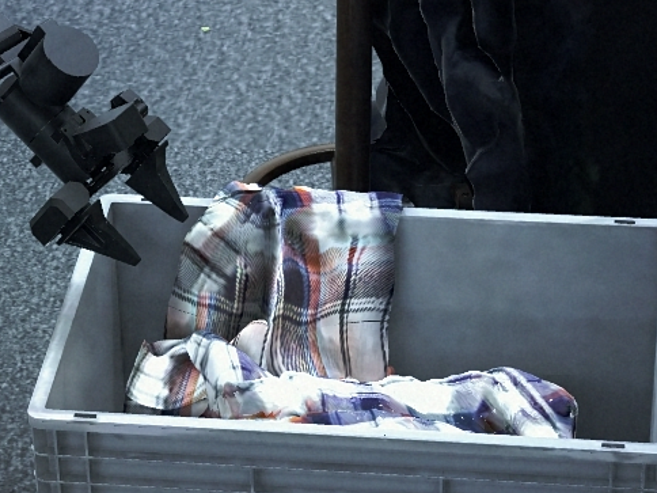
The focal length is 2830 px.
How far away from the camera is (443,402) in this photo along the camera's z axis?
2.864 meters

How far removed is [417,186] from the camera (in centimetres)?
329.6

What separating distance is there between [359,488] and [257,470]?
3.78 inches

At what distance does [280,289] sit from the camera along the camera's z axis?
2872 mm

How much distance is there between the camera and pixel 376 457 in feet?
8.561

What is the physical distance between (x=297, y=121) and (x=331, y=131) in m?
0.062

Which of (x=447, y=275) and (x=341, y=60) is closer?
(x=447, y=275)

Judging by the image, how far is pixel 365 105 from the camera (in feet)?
10.375

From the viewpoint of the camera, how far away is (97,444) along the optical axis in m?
2.639

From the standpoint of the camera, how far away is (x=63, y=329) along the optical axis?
2734 mm

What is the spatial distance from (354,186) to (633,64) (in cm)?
35.6

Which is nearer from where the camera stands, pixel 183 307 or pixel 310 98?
pixel 183 307

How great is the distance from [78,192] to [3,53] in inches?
6.07

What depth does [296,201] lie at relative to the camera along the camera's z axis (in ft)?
9.491

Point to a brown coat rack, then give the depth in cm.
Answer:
[352, 60], 312.8 cm

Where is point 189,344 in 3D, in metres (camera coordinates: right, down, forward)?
(-0.143, 0.101, 2.911)

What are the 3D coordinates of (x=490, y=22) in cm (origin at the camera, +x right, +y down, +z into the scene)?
(16.9, -23.4, 296.3)

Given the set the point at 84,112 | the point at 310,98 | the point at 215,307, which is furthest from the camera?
the point at 310,98
